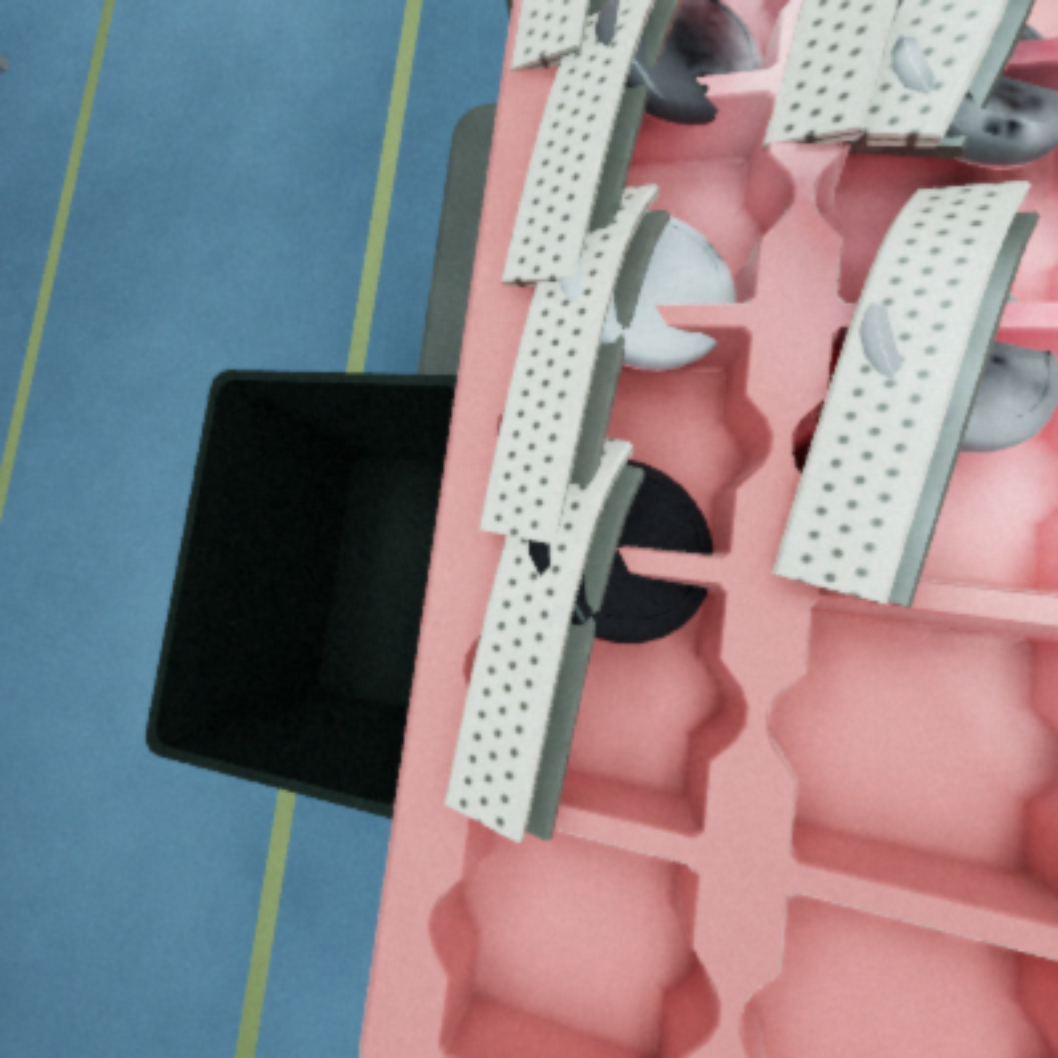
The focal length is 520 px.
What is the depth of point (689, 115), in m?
0.15
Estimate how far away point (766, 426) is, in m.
0.13
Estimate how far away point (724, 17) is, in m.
0.16
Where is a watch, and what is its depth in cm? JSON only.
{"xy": [567, 431], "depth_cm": 13.5}
